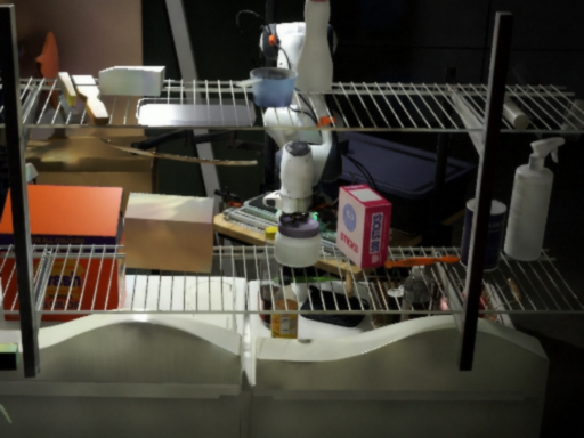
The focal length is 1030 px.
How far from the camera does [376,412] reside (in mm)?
2378

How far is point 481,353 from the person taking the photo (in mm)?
2319

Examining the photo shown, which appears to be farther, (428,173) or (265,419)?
(428,173)

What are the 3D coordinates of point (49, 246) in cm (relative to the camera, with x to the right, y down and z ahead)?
(-52.9, 6.1, 224.2)

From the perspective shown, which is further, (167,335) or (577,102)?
(167,335)

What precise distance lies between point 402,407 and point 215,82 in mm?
867

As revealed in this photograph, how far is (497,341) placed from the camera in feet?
7.581

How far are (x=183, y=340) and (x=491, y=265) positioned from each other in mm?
697

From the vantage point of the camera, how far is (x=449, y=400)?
237.5 centimetres

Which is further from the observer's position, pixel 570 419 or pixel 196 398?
pixel 570 419

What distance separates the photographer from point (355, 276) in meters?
3.096

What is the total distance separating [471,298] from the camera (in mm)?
2008

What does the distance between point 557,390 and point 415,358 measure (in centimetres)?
193.5

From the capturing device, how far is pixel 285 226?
7.138 feet

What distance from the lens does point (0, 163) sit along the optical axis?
13.332ft

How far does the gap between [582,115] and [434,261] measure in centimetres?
43.8

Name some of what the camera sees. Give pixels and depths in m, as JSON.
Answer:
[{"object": "silver-grey slab", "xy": [204, 111], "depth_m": 1.915}, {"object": "white spray bottle", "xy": [536, 186], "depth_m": 2.197}, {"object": "tan box", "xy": [175, 237], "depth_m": 2.105}, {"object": "pink box", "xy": [361, 244], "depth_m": 2.185}, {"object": "blue container", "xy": [272, 94], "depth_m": 1.940}]

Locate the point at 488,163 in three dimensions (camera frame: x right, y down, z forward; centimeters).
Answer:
(36.4, -10.2, 189.8)
